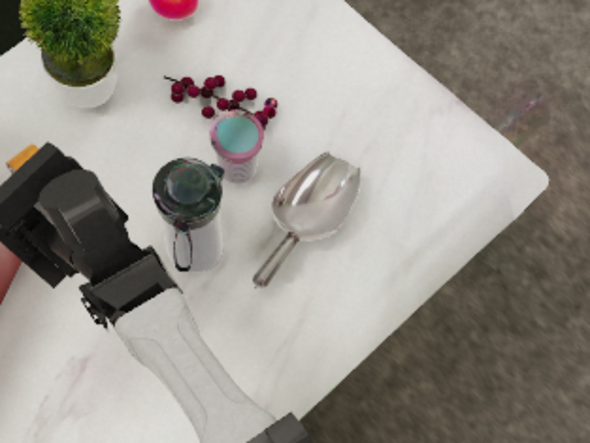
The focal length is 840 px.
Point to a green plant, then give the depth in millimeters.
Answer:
(81, 10), 1057 millimeters

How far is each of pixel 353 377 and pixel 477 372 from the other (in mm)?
290

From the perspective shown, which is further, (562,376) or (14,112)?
(562,376)

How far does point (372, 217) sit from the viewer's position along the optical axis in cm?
121.6

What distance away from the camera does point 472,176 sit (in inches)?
49.29

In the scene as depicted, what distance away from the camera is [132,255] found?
2.721ft

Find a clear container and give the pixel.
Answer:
(174, 185)

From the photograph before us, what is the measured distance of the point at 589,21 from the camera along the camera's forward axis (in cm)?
225.0

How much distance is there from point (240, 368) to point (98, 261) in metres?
0.370

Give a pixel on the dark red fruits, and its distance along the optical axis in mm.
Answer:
[232, 106], 1246 mm

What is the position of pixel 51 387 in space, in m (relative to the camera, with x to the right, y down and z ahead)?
(-0.312, 0.216, 1.100)

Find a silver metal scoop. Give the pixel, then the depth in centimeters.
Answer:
(325, 198), 121.6 centimeters

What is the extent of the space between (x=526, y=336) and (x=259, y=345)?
98.4cm

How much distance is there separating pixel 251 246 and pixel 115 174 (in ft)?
0.703

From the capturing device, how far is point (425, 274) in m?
1.196

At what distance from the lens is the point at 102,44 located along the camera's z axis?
111.1 centimetres

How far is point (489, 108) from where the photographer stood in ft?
6.991

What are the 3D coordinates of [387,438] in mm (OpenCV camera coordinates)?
(205, 480, 1809)

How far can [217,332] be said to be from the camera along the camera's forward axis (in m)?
1.140
